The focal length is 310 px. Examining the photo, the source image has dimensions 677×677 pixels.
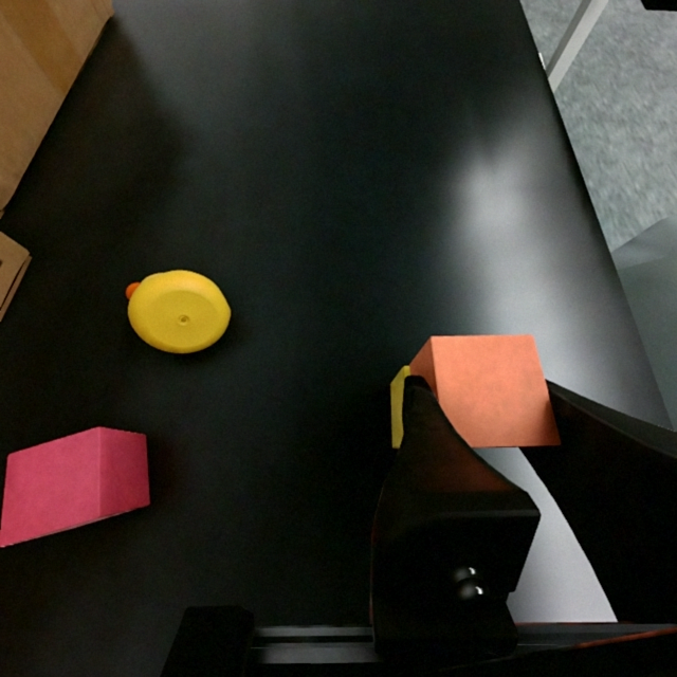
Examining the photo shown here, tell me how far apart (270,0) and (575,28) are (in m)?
1.531

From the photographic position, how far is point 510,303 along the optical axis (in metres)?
0.192

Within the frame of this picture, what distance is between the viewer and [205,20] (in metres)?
0.307

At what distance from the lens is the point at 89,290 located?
0.638 feet

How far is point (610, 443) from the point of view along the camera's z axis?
7.3 cm

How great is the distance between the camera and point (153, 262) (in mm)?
202

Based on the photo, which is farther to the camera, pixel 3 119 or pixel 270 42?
pixel 270 42

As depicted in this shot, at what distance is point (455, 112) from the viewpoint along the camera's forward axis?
25.8 centimetres

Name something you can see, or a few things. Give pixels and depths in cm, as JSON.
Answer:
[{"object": "yellow rubber duck", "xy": [202, 312], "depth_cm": 16.3}, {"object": "bright pink cube block", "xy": [92, 489], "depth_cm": 12.2}, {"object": "orange cube block", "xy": [475, 402], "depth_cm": 9.3}]

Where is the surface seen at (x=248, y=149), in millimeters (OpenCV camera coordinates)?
(-71, -149, 241)

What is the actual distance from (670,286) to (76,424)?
50.9cm

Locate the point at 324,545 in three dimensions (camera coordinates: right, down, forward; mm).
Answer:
(-7, 98, 145)

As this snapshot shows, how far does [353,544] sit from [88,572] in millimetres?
123

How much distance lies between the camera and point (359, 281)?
0.197m

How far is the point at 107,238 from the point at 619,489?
28.3cm

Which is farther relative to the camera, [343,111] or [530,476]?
[343,111]

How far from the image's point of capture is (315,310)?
190mm

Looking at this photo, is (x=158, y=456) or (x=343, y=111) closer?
(x=158, y=456)
